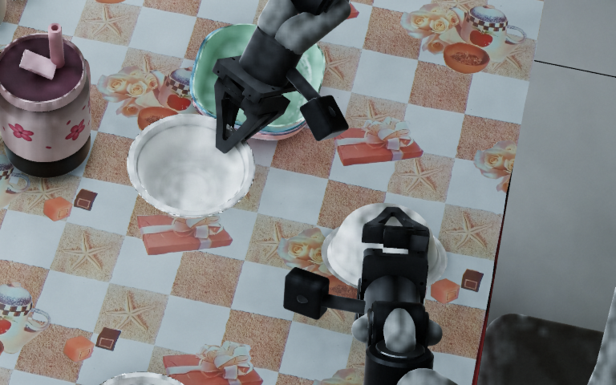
- Is the gap between the camera and the white bowl at column 177, row 187 smaller than 3.5 m?
- yep
- Find which of the spot at column 530, row 131 and the spot at column 394, row 181 lies farther from the camera.
- the spot at column 530, row 131
- what is distance between the white bowl at column 177, row 187 and the blue dish at column 203, row 43
(Unit: m) Round it.
- 0.2 m
- Judge whether the pink dish at column 286, row 135 lies more than 0.9 m away from the camera.
- yep
- In this image, which is closer: the spot at column 572, row 147 or the spot at column 334, row 384?
- the spot at column 334, row 384
